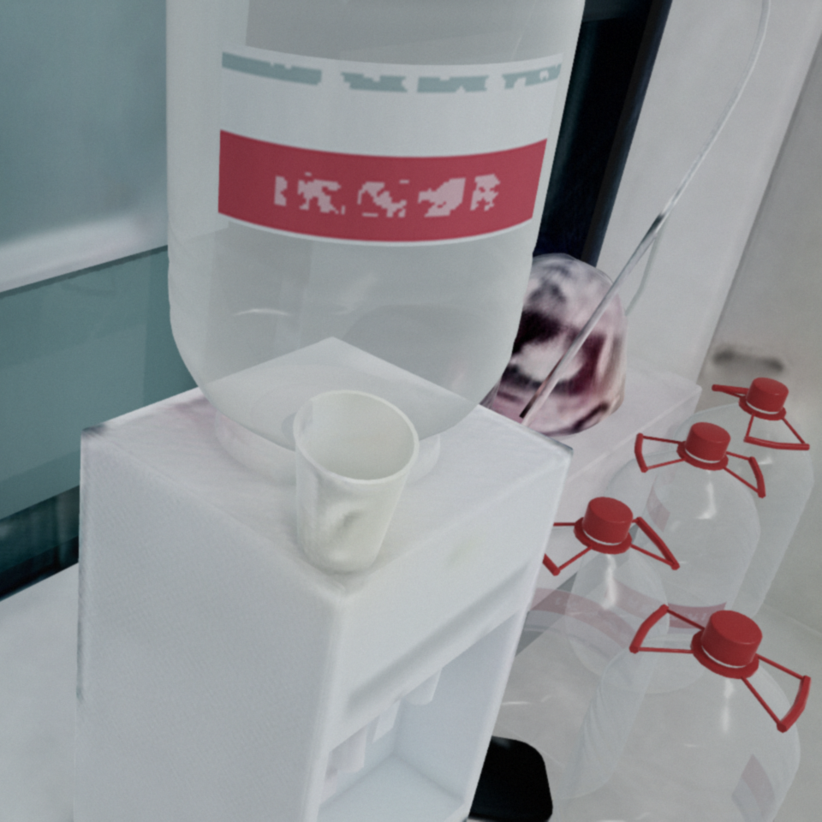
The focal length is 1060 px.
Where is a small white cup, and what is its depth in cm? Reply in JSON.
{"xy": [350, 499], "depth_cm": 64.4}
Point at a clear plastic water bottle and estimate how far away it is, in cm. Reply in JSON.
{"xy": [723, 735], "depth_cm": 124.5}
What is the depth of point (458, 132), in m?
0.600
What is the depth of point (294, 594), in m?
0.728
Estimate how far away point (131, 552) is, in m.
0.839
